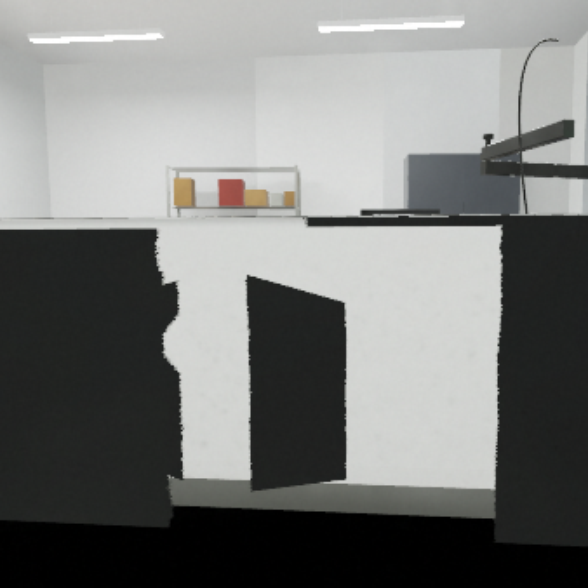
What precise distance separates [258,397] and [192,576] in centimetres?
8.3

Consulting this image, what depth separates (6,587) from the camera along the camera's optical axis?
24.7cm

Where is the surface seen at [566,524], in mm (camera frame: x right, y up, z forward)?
(92, -78, 193)

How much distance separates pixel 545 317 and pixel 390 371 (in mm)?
57

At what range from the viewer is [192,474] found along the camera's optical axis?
23.0cm

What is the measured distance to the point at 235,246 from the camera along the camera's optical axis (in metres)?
0.219

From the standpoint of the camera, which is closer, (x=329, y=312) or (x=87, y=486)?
(x=329, y=312)

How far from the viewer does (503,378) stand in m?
0.192

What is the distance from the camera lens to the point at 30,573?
245 mm

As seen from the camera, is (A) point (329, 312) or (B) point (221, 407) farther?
(B) point (221, 407)

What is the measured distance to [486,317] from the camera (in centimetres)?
20.5

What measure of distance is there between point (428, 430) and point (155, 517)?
104mm

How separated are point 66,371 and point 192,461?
57 millimetres

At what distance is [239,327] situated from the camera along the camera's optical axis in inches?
8.70

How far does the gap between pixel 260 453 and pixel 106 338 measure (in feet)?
0.223

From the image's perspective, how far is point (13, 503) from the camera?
0.227m

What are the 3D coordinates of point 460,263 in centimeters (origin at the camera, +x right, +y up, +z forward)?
(5.9, 1.1, 20.5)

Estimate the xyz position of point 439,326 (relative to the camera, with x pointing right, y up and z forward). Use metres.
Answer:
(0.052, -0.012, 0.208)

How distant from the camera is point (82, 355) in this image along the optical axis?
0.217 meters
